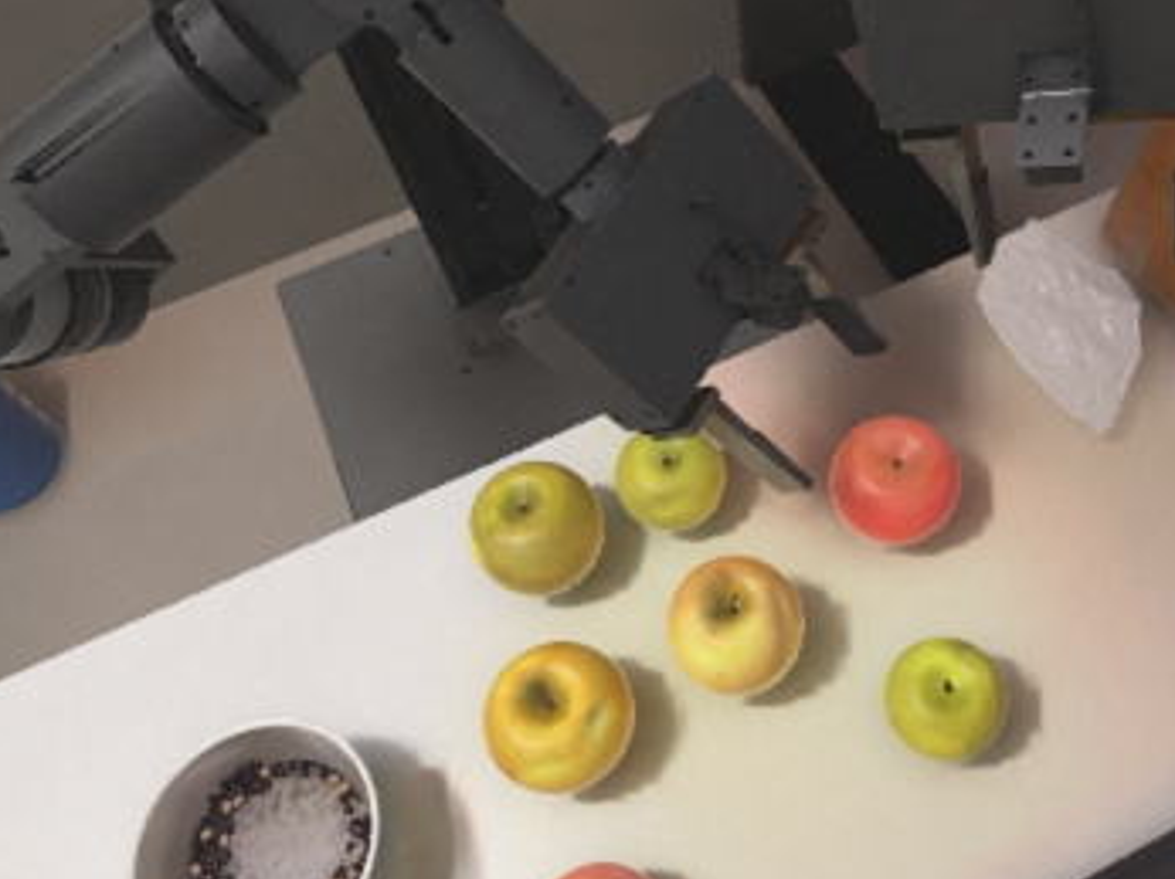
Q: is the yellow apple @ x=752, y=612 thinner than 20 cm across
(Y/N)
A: Y
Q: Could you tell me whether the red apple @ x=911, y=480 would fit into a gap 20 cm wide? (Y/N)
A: Y
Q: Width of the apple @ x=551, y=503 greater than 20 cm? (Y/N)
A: N
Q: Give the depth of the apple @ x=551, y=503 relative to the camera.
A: 61.8 cm
